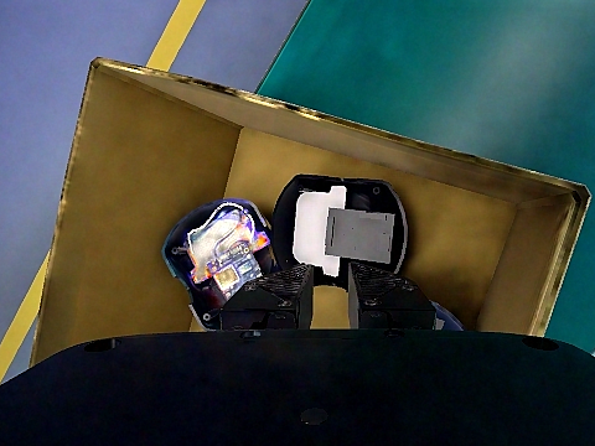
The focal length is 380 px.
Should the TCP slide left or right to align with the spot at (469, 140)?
right
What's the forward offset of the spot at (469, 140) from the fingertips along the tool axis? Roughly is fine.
13 cm
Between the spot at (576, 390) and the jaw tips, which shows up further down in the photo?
the spot at (576, 390)
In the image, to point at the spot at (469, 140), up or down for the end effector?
up
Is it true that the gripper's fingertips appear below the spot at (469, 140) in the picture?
yes
